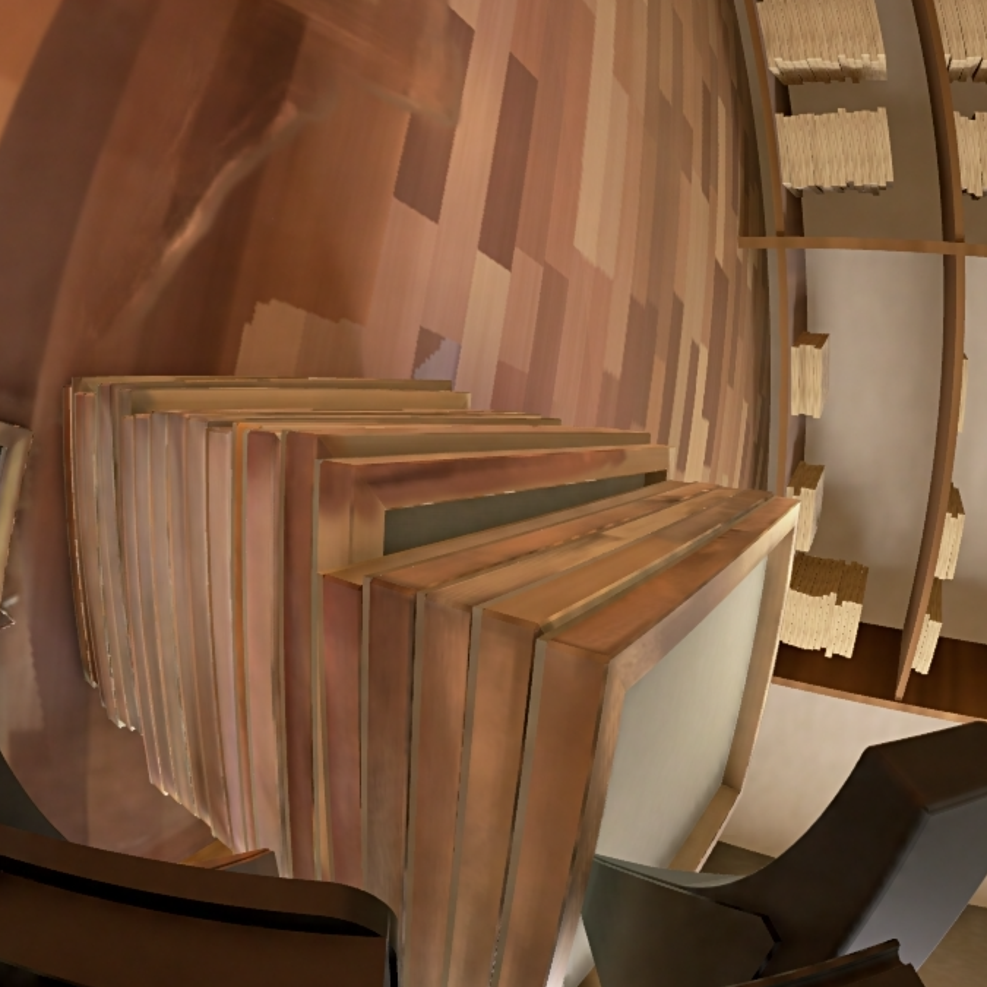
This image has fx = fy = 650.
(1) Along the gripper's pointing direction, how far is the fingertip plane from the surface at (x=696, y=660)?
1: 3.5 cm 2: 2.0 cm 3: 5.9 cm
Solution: 3
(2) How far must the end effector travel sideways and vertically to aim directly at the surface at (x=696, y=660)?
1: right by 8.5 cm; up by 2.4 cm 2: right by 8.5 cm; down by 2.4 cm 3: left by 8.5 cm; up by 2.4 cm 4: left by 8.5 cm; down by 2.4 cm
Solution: 1
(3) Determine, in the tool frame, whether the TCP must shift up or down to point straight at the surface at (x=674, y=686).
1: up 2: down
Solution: 1
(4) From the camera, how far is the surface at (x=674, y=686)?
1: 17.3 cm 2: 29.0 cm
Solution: 1
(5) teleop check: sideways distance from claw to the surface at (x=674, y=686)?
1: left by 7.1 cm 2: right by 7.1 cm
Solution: 2
